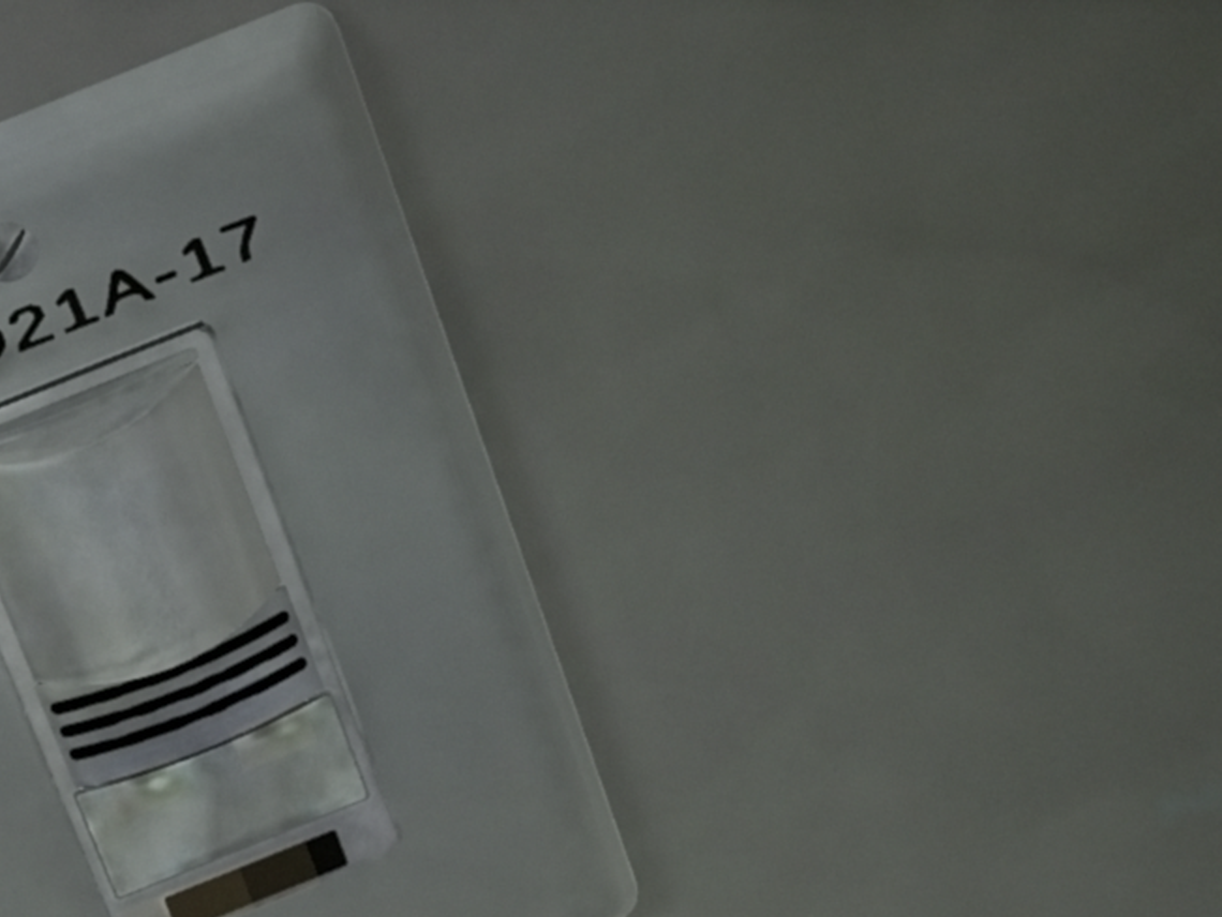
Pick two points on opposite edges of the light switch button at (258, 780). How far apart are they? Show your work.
Actual size ≈ 2.9 cm
Opposite edges: (97, 845), (348, 744)
Size in the image = √((348 − 97)² + (845 − 744)²) = 271 px
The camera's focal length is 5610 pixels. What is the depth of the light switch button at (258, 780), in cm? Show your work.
Depth = focal length × actual size / size in the image = 5610 × 2.9 / 271 = 60.0 cm
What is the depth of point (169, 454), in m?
0.58
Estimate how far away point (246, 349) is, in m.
0.58
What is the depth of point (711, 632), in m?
0.62
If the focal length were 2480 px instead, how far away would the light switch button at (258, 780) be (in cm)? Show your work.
Depth = focal length × actual size / size in the image = 2480 × 2.9 / 271 = 26.5 cm
